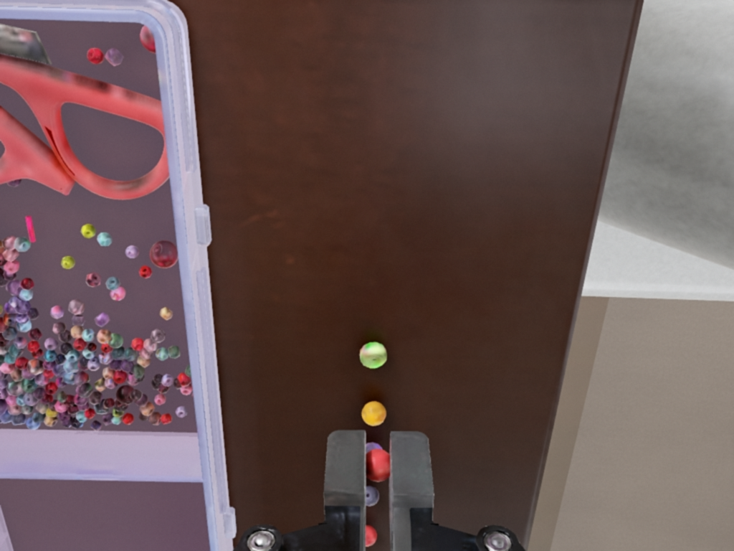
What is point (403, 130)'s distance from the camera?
6.08 inches

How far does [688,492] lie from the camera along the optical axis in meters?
1.244

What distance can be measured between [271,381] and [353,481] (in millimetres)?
59

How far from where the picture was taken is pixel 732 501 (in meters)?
1.254

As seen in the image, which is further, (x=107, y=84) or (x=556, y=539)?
(x=556, y=539)

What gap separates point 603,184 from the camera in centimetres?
16.1

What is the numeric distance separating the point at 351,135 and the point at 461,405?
8.1 centimetres

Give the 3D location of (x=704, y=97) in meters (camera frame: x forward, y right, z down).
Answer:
(0.430, 0.208, -0.110)

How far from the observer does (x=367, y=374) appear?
18.5 centimetres

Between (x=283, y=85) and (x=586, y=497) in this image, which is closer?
(x=283, y=85)

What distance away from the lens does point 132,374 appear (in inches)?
7.11

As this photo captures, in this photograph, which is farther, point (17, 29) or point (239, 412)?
point (239, 412)

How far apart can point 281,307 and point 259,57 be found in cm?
6.1

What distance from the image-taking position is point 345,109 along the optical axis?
152mm

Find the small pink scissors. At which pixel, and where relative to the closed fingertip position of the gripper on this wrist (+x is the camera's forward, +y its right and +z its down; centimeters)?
[44, 97], offset (-0.6, -6.9, -7.7)

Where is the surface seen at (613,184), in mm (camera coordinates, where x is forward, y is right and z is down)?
(492, 174, -64)

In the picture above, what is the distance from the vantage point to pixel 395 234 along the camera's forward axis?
16.6 cm

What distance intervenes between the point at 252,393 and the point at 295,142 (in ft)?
0.233
